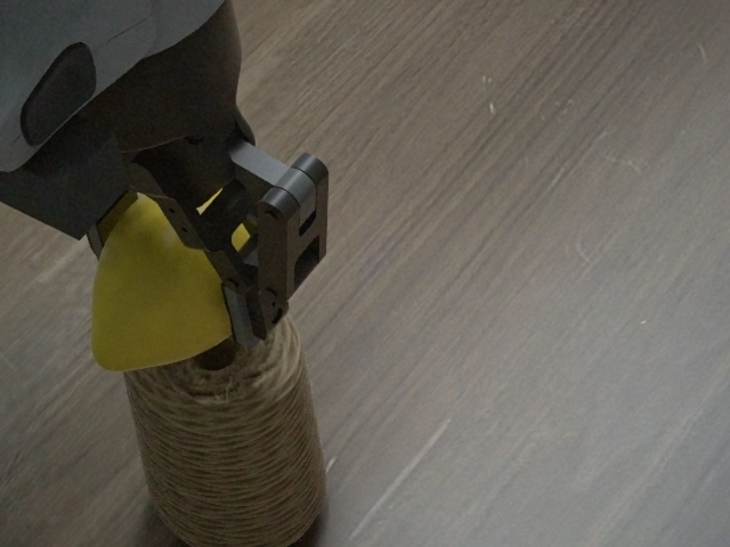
(1) Is the point at <686, 115> less than 23 in away from where the picture was taken?
(A) Yes
(B) No
Solution: (B) No
(2) So how far away from us is the point at <80, 506> in this picture?
(A) 26.3 in
(B) 38.8 in
(C) 17.9 in
(D) 57.1 in
Solution: (B) 38.8 in
(3) How far is the point at <127, 509> located from the point at <657, 70>?
(A) 12.9 in
(B) 24.5 in
Solution: (A) 12.9 in
(4) Camera-to-point at <127, 509> range?
(A) 20.4 in
(B) 38.6 in
(C) 73.4 in
(D) 10.7 in
Solution: (B) 38.6 in
(5) What is the depth value of the point at <704, 374>?
(A) 39.2 in
(B) 9.8 in
(C) 78.5 in
(D) 19.6 in
Solution: (A) 39.2 in
(6) If I'm looking through this camera, how far away is the point at <459, 344>?
(A) 57.8 in
(B) 27.8 in
(C) 40.1 in
Solution: (C) 40.1 in
